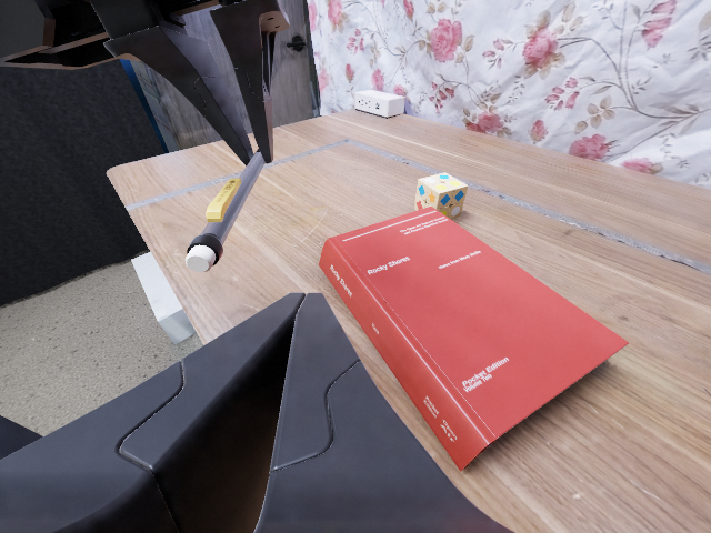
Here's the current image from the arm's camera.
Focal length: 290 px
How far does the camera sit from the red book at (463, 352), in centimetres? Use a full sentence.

From the lens, the red book at (463, 352) is about 21.7 cm away.

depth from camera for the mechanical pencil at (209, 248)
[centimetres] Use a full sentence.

In this image, the depth of the mechanical pencil at (209, 248) is roughly 9.4 cm.

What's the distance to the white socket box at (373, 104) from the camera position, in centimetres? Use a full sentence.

The camera depth at the white socket box at (373, 104) is 83.1 cm.

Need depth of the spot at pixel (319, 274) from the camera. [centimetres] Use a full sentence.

The spot at pixel (319, 274) lies at roughly 34.0 cm from the camera.

